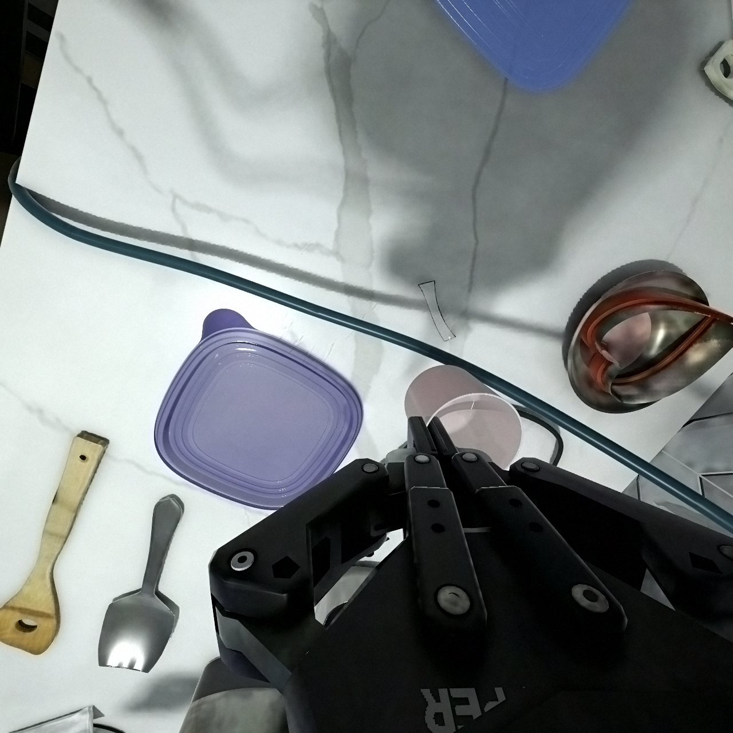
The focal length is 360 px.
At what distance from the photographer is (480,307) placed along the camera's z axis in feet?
1.041

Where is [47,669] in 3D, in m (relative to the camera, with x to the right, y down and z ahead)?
(-0.377, 0.358, 0.420)

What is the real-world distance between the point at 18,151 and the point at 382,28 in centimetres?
54.4

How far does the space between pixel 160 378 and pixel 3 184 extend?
120.1 centimetres

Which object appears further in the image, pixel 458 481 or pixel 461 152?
pixel 461 152

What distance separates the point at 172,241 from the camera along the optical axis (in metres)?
0.271

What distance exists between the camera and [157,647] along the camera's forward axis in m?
0.406

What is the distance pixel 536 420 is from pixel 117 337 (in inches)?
15.18

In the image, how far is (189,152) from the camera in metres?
0.252

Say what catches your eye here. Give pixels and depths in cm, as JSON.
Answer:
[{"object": "dark teal cable", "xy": [89, 238], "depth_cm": 23.7}, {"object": "purple lid", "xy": [246, 433], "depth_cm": 33.5}, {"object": "metal utensil", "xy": [126, 629], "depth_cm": 40.3}, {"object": "wooden utensil", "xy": [39, 582], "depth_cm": 36.7}]

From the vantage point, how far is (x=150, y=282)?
0.919 ft

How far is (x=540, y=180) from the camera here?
28.5 centimetres

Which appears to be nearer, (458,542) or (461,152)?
(458,542)

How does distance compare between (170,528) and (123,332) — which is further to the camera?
(170,528)

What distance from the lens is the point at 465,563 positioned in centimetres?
7.3

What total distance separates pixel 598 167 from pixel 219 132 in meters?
0.292

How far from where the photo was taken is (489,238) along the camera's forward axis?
29.7 cm

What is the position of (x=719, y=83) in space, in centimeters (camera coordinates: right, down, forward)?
(25.8, -20.6, 26.0)
